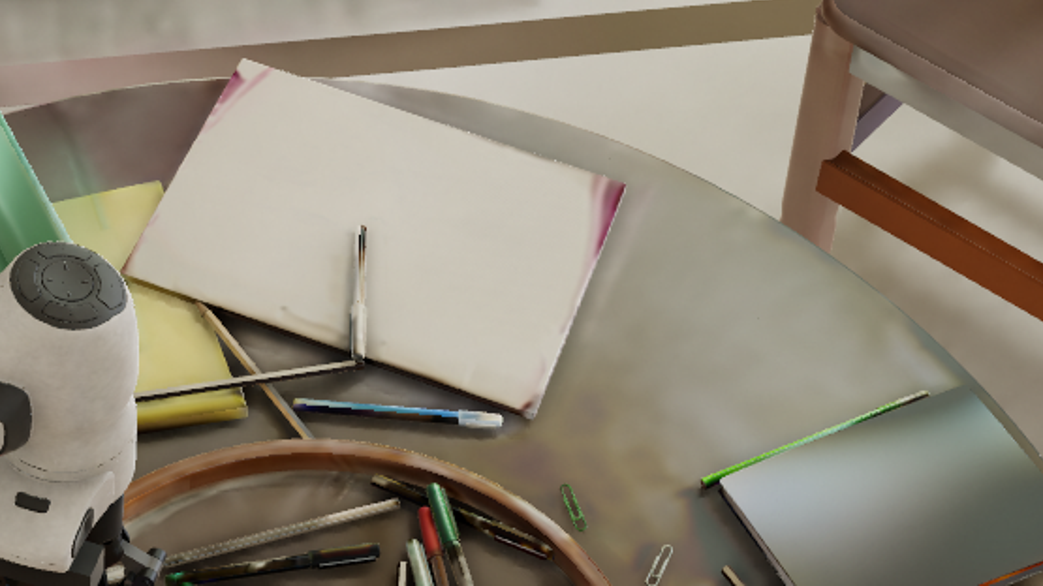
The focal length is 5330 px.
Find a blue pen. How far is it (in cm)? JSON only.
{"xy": [395, 412], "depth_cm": 368.8}
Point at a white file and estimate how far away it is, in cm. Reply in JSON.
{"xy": [474, 254], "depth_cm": 378.1}
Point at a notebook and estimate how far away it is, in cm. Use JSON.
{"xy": [965, 483], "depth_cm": 367.8}
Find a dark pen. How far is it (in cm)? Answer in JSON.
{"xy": [209, 573], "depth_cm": 356.1}
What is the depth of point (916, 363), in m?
3.764
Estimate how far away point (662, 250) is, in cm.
381.5
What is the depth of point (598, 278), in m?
3.793
